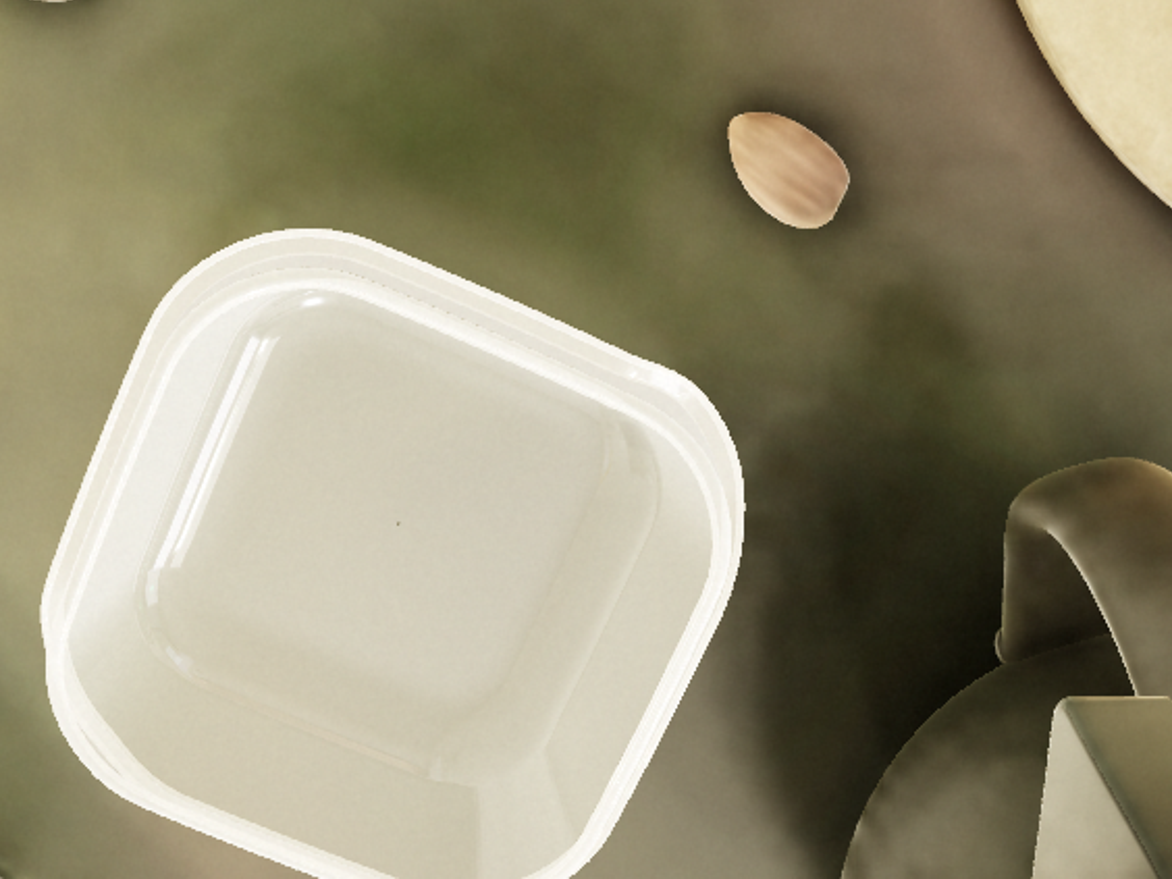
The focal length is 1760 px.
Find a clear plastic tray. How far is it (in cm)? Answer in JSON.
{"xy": [204, 595], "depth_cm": 28.1}
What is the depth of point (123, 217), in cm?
26.6
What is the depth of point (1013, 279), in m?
0.272
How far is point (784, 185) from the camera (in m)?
0.259
